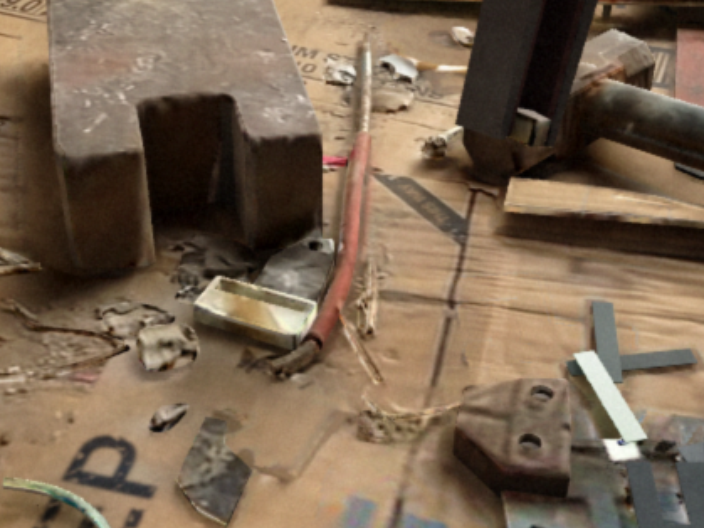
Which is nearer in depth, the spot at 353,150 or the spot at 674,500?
spot at 674,500
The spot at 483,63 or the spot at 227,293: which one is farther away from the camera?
spot at 227,293
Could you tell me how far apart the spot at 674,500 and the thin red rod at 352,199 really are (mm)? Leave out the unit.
200
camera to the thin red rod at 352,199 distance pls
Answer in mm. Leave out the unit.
524
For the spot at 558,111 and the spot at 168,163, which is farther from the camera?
spot at 168,163
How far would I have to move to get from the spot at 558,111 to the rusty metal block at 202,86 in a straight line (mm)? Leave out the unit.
179
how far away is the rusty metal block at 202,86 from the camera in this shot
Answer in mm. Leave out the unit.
504
